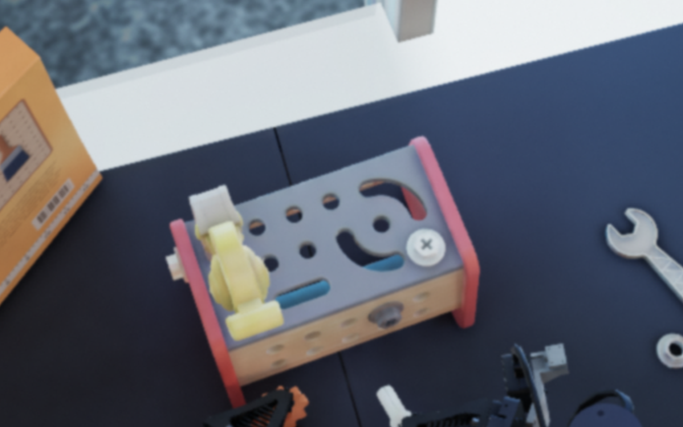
what is distance between the grey toy wrench @ (637, 248) and the surface at (527, 224)

Estimated: 0.1 m.

Where along the depth axis is the grey toy wrench @ (637, 248), counting from the camera?

Looks like 1.3 m.

Give me the depth of the surface at (527, 224).

I'd estimate 1.3 m.

Could you check if the surface at (592, 166) is closer to the camera than 0.9 m? Write 1 for yes and 0 for no.

0

Could you estimate how far the surface at (52, 391) is from the camera?

About 1.3 m from the camera.

What's the distance to the surface at (519, 224) from the camera position?

Somewhere near 1.3 m.

quick q: the surface at (370, 203) under 3 m from the cam? Write 1 for yes and 0 for no.

1

Which object lies further away from the lens, the surface at (235, 214) or the surface at (627, 354)?

The surface at (627, 354) is more distant.

